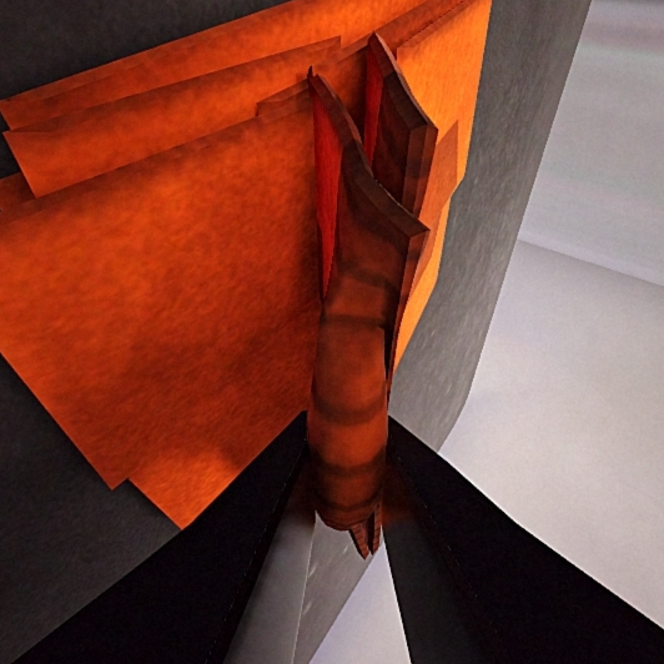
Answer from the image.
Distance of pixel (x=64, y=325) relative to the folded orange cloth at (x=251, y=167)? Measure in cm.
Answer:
approximately 5.1 cm
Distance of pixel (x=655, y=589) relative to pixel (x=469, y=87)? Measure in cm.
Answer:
approximately 71.3 cm
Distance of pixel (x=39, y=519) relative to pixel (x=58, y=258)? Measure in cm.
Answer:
approximately 8.3 cm
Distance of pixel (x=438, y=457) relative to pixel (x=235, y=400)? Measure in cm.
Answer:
approximately 8.4 cm
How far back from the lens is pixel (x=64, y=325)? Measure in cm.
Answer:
approximately 8.2 cm
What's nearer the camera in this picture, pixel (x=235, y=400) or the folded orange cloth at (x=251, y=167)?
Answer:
the folded orange cloth at (x=251, y=167)
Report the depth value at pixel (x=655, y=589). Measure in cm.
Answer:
approximately 57.9 cm
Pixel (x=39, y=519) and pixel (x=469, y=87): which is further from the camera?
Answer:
pixel (x=469, y=87)
